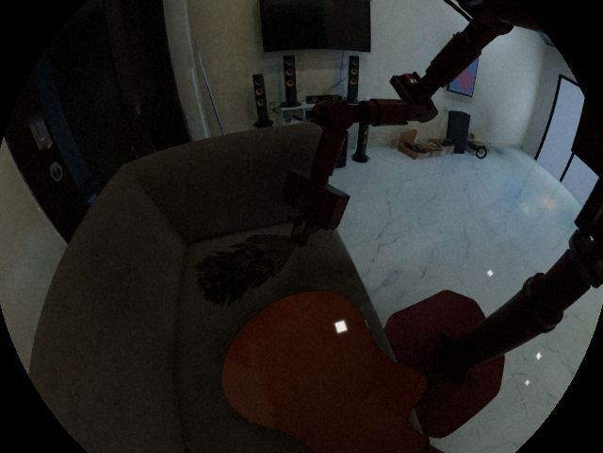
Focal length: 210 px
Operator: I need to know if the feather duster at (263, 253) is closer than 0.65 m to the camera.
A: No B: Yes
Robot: B
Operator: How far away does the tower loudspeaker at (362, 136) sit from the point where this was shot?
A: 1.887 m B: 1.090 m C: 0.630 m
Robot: A
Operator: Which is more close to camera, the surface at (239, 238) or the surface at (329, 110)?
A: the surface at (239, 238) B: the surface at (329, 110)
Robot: B
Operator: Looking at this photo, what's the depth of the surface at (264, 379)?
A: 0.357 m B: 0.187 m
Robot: A
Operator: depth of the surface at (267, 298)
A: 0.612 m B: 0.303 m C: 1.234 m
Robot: A
